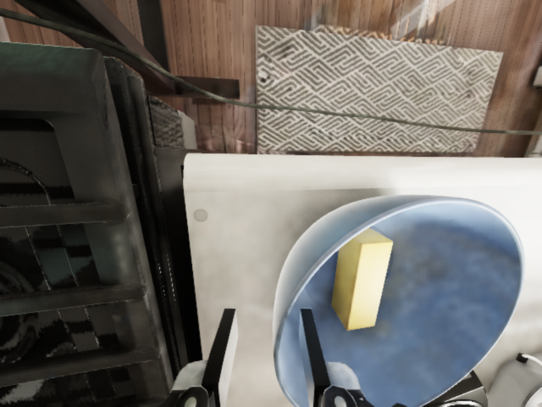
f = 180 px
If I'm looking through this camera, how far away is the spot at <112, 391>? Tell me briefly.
18.0 cm from the camera.
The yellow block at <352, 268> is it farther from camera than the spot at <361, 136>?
No
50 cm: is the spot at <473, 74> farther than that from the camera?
Yes
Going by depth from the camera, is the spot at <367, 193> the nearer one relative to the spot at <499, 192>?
Yes
